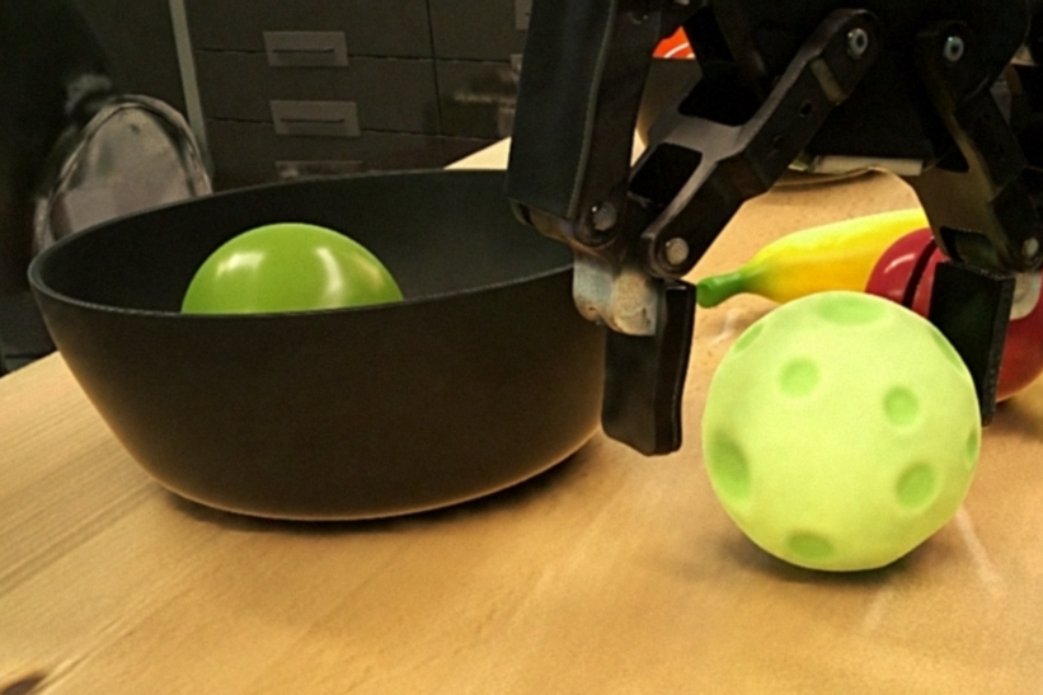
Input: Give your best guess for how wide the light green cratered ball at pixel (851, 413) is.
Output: 64 mm
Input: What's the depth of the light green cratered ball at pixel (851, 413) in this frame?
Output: 342 mm
